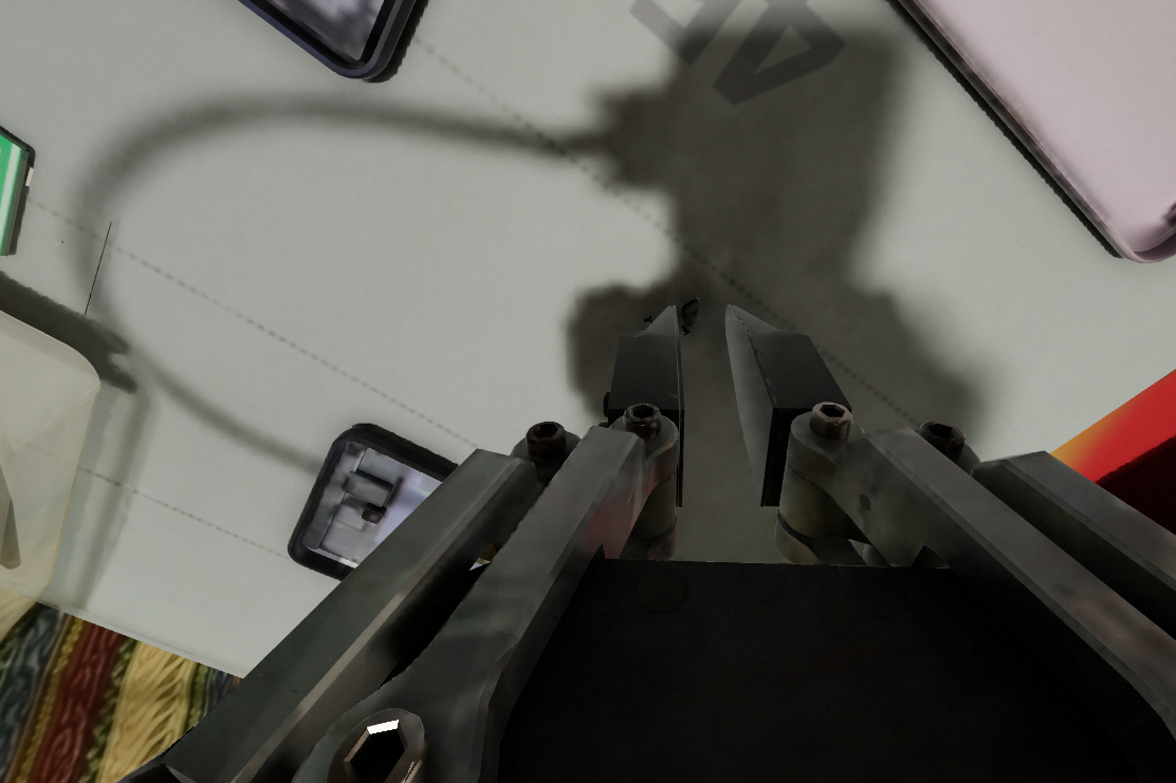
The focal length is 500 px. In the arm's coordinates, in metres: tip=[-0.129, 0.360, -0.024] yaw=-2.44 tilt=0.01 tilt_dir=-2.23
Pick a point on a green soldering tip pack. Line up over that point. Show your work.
Green soldering tip pack: pixel (36, 239)
Where the gripper would land: (697, 302)
Gap right in the picture ≈ -0.183 m
Gap up in the picture ≈ 0.020 m
Picture right, in the arm's axes = (cos(yaw), sin(yaw)) = (cos(-2.44), sin(-2.44)) = (-0.764, -0.645)
Picture up, in the arm's axes = (-sin(yaw), cos(yaw)) = (0.645, -0.764)
Move = gap right × picture right + gap up × picture up = -0.183 × (-0.764, -0.645) + 0.020 × (0.645, -0.764) = (0.153, 0.103) m
Goal = tip + move = (-0.129, 0.360) + (0.153, 0.103) = (0.024, 0.463) m
Length of the move = √(0.153² + 0.103²) = 0.184 m
Lined up to begin with (within 0.02 m)? 0.184 ≥ 0.02, so no
